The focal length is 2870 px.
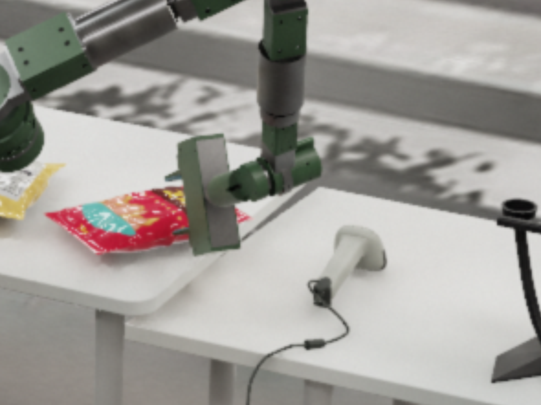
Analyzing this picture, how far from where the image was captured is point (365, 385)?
145.77 inches

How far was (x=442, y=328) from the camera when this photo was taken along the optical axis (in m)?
3.838

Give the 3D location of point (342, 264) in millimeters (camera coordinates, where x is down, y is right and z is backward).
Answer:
(85, 97, -3901)

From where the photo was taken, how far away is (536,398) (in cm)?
365.7

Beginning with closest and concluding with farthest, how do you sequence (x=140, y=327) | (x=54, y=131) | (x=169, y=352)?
(x=140, y=327), (x=54, y=131), (x=169, y=352)

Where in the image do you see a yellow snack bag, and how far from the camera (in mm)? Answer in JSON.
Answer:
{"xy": [0, 198], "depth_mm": 3976}

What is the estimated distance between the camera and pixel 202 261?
3.941 metres

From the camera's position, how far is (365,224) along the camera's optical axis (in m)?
4.155

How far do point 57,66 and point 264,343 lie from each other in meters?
0.557

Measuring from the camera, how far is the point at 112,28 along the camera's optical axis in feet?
11.223

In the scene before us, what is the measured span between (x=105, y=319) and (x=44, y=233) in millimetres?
164

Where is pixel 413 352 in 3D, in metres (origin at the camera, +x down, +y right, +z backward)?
(0.198, 0.188, -3.766)

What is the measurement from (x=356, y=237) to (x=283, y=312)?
16.9 cm

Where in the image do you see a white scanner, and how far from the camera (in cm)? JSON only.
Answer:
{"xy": [364, 248], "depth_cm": 395.3}

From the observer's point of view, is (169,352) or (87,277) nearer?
(87,277)

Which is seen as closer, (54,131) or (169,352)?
(54,131)

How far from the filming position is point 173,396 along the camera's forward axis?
206.68 inches

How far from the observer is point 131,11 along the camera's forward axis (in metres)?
3.422

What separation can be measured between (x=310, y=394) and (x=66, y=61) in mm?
651
